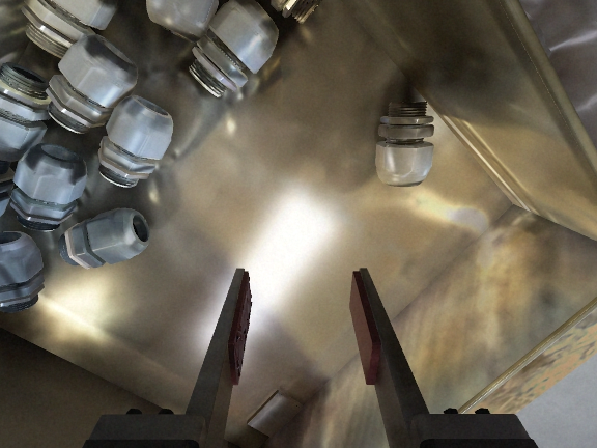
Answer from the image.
[request] How far away from the viewer does the gland @ (x=403, y=118) sit?
[A] 7.1 inches
[B] 14.4 inches
[C] 5.0 inches
[D] 10.1 inches
[reply] A
[request] I'd like the distance from the camera to the surface at (x=283, y=147).
[A] 15.8 inches
[B] 8.2 inches
[reply] B
[request] How far is the surface at (x=541, y=74) to the gland @ (x=403, y=118)?
[A] 4.4 inches
[B] 3.0 inches
[reply] B
[request] Out of the surface at (x=345, y=231) and the surface at (x=552, y=294), which one is the farther away?
[A] the surface at (x=552, y=294)
[B] the surface at (x=345, y=231)
[reply] B
[request] The surface at (x=541, y=74) and the surface at (x=240, y=411): which of them is farther from the lens?
[A] the surface at (x=541, y=74)
[B] the surface at (x=240, y=411)
[reply] B
[request] Say the depth of the surface at (x=217, y=117).
[A] 7.8 inches
[B] 5.1 inches
[C] 12.1 inches
[D] 18.7 inches
[reply] A
